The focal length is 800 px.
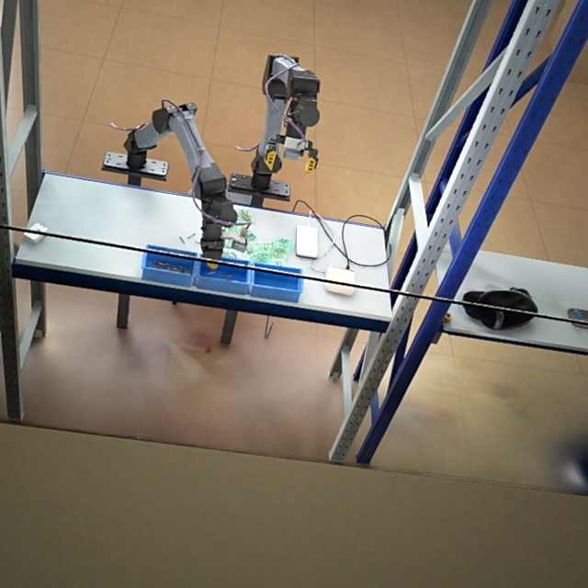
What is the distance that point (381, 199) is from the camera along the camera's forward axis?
4110 mm

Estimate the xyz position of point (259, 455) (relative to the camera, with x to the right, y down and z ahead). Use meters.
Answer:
(-0.125, 0.586, 2.927)

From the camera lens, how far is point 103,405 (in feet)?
9.62

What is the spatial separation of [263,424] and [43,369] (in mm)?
840

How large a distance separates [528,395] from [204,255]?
5.783ft

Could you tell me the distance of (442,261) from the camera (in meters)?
2.63

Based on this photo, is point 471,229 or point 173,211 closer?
point 471,229

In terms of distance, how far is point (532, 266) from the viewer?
271.1 centimetres

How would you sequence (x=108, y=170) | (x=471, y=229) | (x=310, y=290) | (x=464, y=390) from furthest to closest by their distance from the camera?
(x=464, y=390), (x=108, y=170), (x=310, y=290), (x=471, y=229)

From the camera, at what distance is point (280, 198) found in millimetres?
2679

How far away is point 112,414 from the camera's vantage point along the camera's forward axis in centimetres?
291.5

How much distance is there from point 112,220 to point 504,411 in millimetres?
1806

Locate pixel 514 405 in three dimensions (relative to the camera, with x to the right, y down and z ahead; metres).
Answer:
(0.914, 0.464, 3.343)

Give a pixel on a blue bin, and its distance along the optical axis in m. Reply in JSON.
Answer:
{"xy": [157, 275], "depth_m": 2.286}

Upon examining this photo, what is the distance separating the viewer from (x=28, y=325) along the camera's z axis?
2877 mm

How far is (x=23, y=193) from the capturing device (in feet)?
11.82

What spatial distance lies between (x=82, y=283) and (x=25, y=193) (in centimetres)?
147.4

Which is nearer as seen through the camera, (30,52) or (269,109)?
(30,52)
